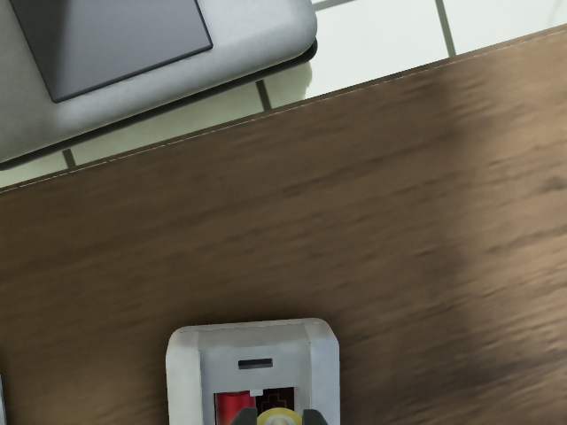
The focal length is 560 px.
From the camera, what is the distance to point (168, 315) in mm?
153

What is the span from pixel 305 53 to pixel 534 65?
2.103 ft

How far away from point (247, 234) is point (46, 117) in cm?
58.6

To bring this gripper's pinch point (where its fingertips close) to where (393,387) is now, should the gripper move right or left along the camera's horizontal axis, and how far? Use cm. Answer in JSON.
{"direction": "right", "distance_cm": 3.3}

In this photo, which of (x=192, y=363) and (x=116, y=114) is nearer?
(x=192, y=363)

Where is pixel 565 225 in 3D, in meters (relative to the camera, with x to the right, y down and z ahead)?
(0.082, 0.004, 0.164)

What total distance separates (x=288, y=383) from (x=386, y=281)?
41mm

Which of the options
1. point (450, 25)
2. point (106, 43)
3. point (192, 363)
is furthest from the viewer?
point (450, 25)

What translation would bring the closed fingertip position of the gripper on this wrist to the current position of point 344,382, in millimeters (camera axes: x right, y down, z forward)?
(18, 6, 52)

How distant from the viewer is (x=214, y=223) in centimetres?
15.1

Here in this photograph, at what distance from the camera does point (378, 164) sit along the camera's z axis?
154 mm

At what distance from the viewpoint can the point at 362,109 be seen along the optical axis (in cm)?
15.2

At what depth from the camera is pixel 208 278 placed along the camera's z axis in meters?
0.153

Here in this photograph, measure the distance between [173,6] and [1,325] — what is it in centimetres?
57.2

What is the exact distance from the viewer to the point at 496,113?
0.156m

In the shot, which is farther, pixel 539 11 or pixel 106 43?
pixel 539 11

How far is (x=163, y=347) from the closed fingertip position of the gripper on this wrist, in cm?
5.5

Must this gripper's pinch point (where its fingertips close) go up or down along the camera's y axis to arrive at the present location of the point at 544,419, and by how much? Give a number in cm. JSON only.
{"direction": "down", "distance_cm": 2.0}

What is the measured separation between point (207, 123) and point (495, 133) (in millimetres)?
742

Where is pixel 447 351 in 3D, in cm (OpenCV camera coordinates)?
(4.8, 4.1, 16.5)

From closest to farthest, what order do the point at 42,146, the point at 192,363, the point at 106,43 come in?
the point at 192,363
the point at 106,43
the point at 42,146

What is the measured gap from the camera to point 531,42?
0.508 feet

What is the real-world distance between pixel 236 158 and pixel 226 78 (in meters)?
0.575

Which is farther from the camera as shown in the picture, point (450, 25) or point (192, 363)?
point (450, 25)

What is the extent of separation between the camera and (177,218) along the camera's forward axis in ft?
0.492

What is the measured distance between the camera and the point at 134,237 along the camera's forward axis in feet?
0.490

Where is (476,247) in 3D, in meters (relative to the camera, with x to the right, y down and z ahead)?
(0.055, 0.010, 0.161)
